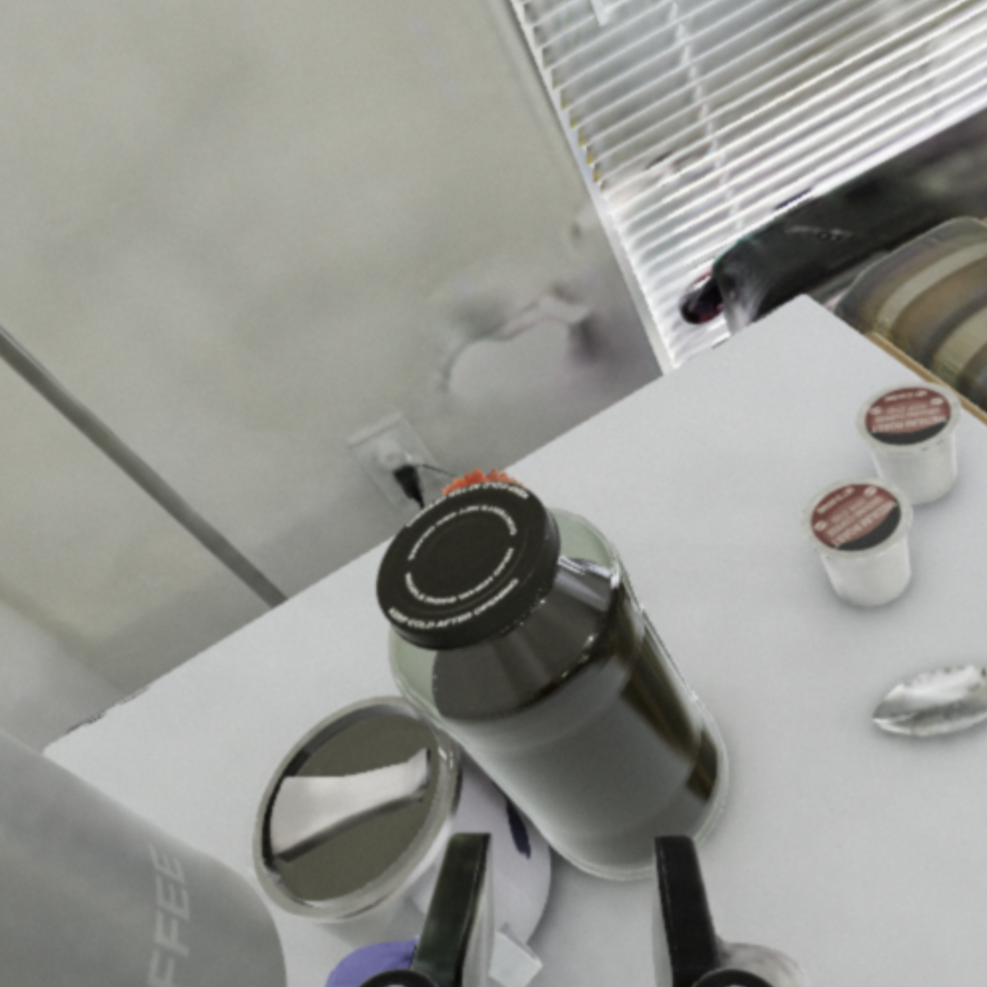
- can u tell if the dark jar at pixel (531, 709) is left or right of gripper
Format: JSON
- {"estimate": "left"}
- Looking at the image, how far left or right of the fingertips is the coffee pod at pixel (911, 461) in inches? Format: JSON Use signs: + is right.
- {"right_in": 6}
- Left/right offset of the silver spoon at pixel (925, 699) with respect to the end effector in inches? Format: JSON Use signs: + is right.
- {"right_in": 6}
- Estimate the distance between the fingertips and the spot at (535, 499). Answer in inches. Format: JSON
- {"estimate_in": 6}
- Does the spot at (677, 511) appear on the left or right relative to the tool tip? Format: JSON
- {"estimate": "right"}
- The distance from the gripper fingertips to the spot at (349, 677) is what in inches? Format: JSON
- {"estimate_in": 16}
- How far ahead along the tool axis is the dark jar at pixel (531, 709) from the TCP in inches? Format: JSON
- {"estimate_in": 5}
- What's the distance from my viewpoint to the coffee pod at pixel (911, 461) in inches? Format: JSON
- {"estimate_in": 17}
